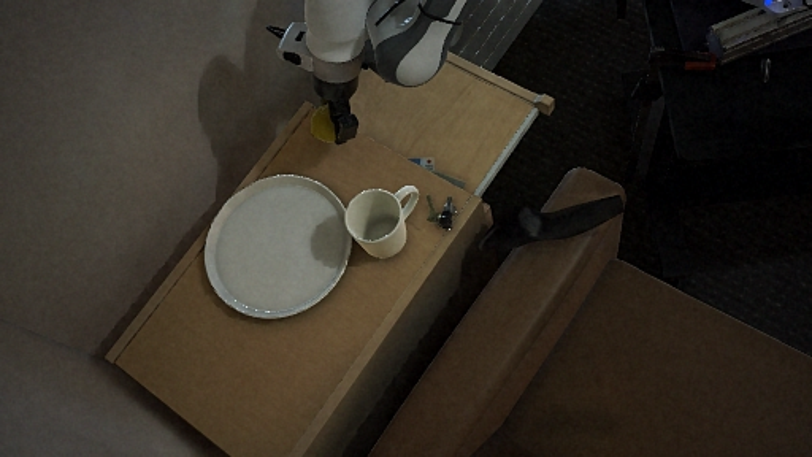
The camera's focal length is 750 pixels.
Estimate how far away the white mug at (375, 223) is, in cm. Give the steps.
Actual size ~ 10.5 cm
Edge pixels: (367, 252), (386, 190)
Apparent size = sqrt((386 - 367)**2 + (252 - 190)**2) = 65 px
Distance = focal length * actual size / apparent size = 750 * 10.5 / 65 = 121.2 cm
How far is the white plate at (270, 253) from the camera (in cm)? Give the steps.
Actual size ~ 26.3 cm
Edge pixels: (223, 301), (332, 192)
Apparent size = sqrt((332 - 223)**2 + (301 - 192)**2) = 154 px
Distance = focal length * actual size / apparent size = 750 * 26.3 / 154 = 128.1 cm
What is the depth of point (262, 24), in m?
1.36
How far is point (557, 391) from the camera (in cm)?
140.6
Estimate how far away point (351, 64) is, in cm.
112.6
